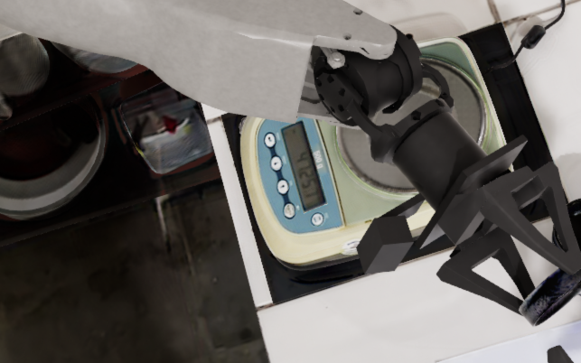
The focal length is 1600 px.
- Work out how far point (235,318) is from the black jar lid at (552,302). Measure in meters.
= 1.32
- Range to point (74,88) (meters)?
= 2.11
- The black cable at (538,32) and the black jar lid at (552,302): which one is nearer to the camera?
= black jar lid
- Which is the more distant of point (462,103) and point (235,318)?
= point (235,318)
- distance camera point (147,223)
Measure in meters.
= 2.51
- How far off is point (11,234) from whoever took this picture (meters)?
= 2.39
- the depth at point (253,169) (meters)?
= 1.50
